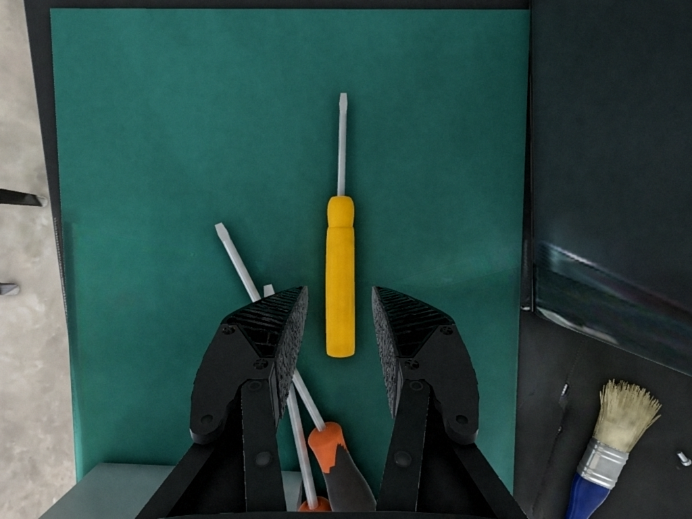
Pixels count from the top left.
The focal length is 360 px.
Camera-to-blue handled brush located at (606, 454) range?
24.2 cm

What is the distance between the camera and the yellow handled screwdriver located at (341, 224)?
22.4 cm

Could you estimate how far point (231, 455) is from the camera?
9.6 cm

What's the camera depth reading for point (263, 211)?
24.0 cm

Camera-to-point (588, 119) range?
18.3 cm

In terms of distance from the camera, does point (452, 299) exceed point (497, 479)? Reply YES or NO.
YES

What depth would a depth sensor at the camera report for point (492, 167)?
23.9 cm

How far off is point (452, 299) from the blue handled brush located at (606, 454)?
14.7 cm

